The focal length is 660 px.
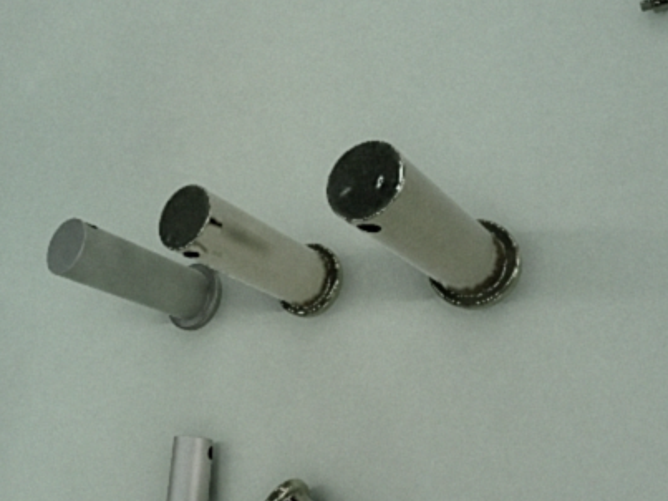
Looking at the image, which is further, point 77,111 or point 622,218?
point 77,111

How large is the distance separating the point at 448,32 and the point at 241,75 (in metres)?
0.095

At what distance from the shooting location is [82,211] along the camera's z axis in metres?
0.317

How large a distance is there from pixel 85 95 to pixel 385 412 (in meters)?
0.254

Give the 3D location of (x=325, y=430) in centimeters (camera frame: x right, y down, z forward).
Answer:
(-0.4, 5.5, 21.0)

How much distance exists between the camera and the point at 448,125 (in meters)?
0.221

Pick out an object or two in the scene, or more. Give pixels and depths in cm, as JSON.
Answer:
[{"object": "thick pin", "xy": [115, 271], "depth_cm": 21.0}, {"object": "silver metal pin", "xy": [219, 223], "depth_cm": 17.6}]

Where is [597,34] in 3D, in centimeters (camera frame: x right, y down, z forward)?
(7.5, -6.3, 20.4)

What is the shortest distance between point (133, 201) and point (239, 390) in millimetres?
114

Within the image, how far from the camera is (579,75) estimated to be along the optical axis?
7.99 inches

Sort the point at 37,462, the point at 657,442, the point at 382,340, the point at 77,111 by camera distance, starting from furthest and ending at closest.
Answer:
the point at 77,111
the point at 37,462
the point at 382,340
the point at 657,442

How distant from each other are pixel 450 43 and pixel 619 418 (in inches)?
4.99

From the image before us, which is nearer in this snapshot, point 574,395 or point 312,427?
point 574,395

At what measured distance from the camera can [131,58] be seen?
0.338 m

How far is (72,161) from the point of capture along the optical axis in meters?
0.338

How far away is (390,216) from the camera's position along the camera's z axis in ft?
0.480

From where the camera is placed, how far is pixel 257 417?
0.735 ft

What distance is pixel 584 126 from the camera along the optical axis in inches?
7.77
